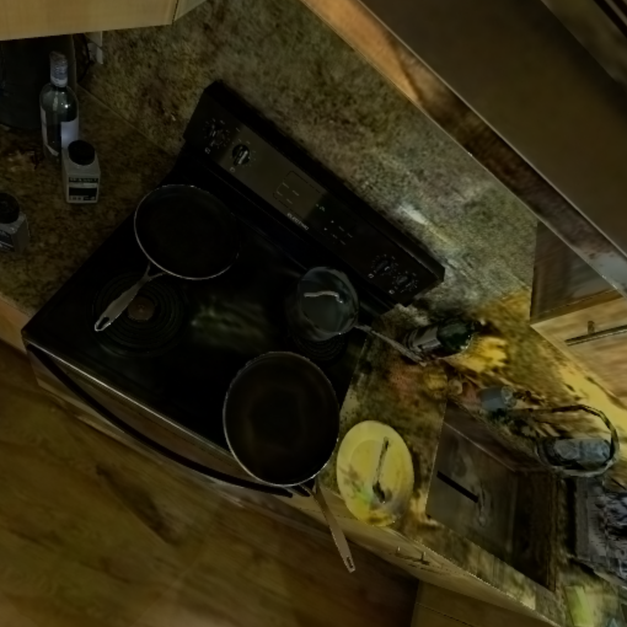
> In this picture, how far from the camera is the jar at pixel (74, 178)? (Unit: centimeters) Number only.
87.4
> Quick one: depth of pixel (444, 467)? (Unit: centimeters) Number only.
156.6
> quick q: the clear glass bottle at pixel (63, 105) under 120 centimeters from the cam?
yes
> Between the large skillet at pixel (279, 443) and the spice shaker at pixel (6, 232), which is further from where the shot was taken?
large skillet
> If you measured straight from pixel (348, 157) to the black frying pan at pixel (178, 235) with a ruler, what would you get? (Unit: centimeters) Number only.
47.8
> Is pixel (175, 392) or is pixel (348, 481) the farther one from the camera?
pixel (348, 481)
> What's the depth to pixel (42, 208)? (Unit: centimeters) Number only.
92.0
